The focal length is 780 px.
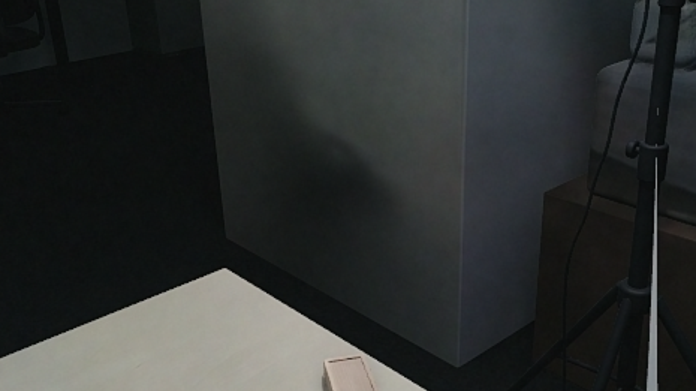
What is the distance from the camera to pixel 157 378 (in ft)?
2.861

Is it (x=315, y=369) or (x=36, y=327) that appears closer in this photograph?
(x=315, y=369)

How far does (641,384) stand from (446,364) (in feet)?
1.659

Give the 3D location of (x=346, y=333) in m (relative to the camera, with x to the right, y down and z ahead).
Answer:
(-0.004, 0.404, 2.287)

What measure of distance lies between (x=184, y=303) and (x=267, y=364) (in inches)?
7.33

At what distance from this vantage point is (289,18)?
221.5cm

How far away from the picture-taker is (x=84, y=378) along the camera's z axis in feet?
2.876

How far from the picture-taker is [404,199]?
206.6 centimetres

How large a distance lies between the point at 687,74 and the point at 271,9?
1.148m

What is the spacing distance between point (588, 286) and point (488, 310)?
1.032ft

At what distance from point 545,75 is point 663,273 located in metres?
0.579

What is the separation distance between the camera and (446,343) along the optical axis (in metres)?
2.107

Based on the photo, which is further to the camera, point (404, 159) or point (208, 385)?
point (404, 159)

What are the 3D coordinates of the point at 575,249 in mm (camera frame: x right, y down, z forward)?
(554, 131, 1901)

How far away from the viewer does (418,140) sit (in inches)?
77.21

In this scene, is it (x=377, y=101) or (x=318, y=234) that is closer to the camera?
(x=377, y=101)

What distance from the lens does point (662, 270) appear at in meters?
1.736

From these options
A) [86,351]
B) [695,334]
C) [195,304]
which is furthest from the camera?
[695,334]

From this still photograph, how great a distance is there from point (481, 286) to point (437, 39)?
669 millimetres

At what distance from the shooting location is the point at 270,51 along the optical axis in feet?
7.654

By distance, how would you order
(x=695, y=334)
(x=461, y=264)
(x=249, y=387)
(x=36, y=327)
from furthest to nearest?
(x=36, y=327) → (x=461, y=264) → (x=695, y=334) → (x=249, y=387)

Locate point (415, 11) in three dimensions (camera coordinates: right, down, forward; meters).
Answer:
(0.159, -0.433, 1.843)

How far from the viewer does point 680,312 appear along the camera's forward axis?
1732 millimetres
